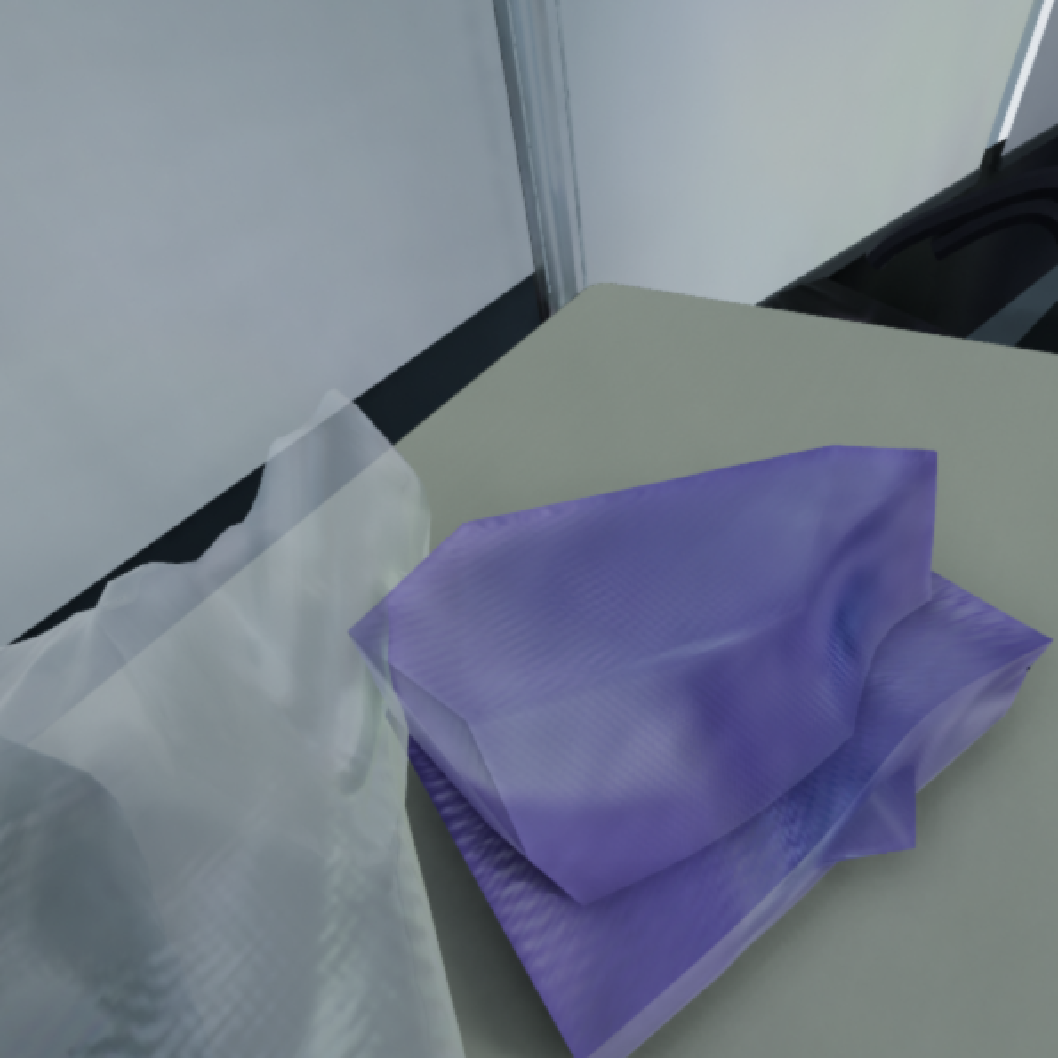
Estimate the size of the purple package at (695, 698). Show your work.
Real span ≈ 12.4 cm
Edge pixels: (457, 846), (931, 553)
Span in pixels = √((931 - 457)² + (846 - 553)²) = 557 px
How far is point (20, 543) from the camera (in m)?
0.359
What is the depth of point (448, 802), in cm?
12.6
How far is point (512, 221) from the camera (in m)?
0.612
